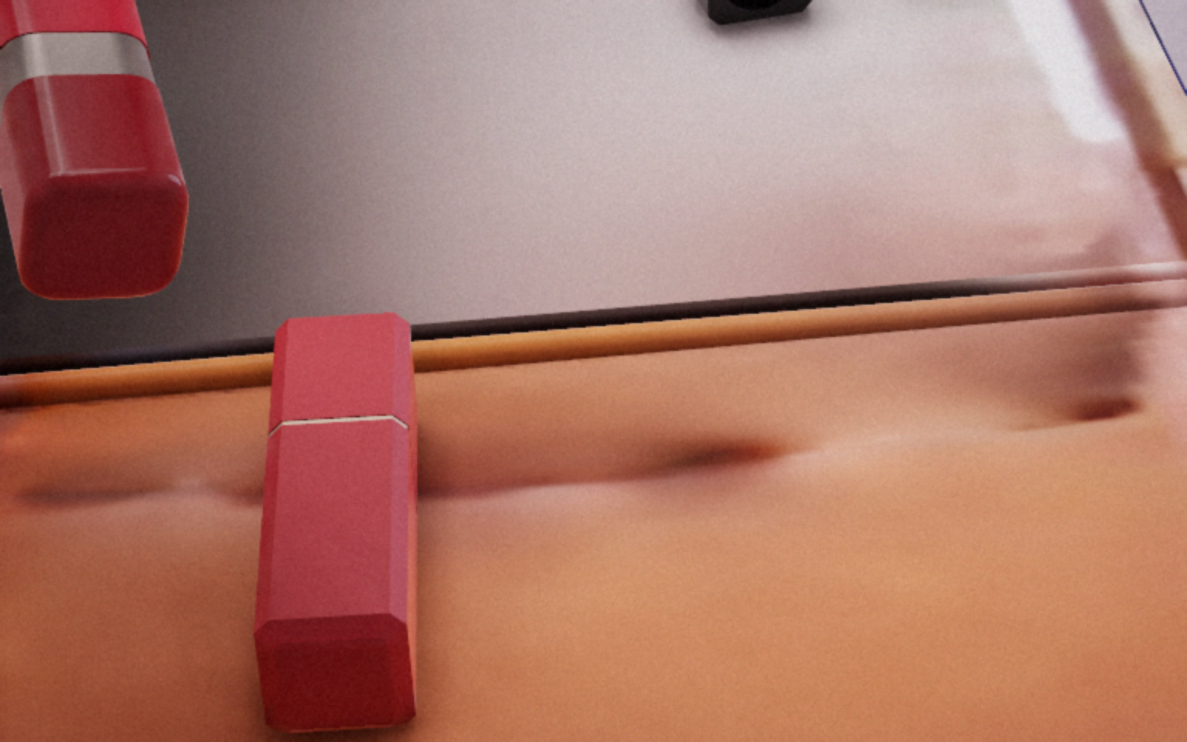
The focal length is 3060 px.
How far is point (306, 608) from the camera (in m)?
0.411
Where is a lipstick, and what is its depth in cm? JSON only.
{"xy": [74, 124], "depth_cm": 38.3}
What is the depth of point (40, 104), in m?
0.385
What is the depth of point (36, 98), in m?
0.386
